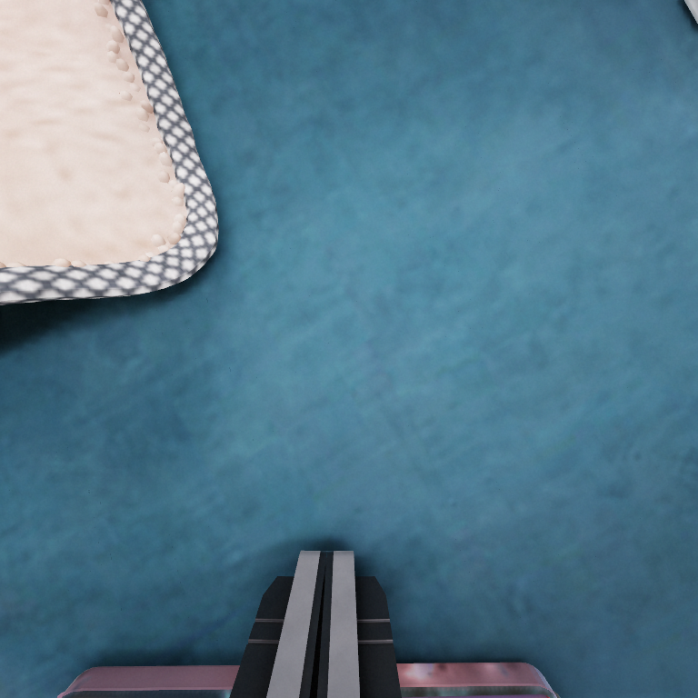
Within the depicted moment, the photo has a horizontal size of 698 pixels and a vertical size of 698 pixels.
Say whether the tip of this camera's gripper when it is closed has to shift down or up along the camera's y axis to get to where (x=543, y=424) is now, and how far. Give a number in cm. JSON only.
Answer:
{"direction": "up", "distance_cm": 4.1}

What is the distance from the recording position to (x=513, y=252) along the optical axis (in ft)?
0.283

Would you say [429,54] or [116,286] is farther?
[429,54]

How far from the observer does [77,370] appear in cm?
8.3

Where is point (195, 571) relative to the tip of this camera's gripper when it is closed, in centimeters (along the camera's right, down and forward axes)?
(-3.6, -0.2, 0.9)

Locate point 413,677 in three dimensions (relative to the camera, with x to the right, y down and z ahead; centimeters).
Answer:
(1.6, 8.3, 7.7)

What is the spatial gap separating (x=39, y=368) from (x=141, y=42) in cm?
9.2

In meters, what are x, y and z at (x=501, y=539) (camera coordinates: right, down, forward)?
(0.041, 0.052, 0.084)

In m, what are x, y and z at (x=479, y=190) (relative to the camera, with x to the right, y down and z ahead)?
(0.037, -0.045, 0.087)

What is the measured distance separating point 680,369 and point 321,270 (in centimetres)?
10.4

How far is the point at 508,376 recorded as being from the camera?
3.35 inches

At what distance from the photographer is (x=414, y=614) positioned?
0.083m

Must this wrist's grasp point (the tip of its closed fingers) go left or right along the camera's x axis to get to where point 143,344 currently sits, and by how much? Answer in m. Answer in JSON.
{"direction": "left", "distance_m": 0.051}

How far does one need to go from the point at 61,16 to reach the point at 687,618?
0.229 meters

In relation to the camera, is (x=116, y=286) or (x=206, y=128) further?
(x=206, y=128)

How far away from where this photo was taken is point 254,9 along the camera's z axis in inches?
3.44

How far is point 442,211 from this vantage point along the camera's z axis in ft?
0.283

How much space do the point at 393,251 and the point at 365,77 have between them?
0.166ft

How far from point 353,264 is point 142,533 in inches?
3.63

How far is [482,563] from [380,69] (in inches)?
5.54

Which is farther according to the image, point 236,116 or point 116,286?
point 236,116

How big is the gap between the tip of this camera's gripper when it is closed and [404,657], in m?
0.031

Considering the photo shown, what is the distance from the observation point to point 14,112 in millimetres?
66

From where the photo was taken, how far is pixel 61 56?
7.6 cm

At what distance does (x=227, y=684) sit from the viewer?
75 mm
